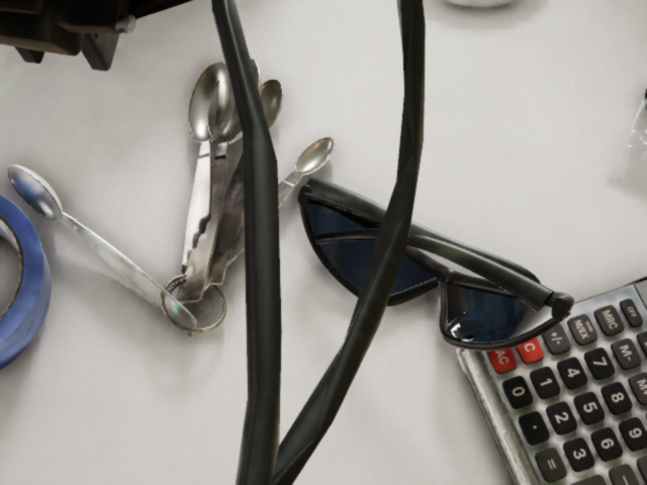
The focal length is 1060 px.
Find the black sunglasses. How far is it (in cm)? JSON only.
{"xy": [507, 310], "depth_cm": 49.4}
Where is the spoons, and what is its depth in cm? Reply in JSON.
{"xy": [216, 215], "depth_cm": 51.6}
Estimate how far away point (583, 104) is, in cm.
58.1
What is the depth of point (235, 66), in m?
0.22
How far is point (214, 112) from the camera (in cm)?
55.6
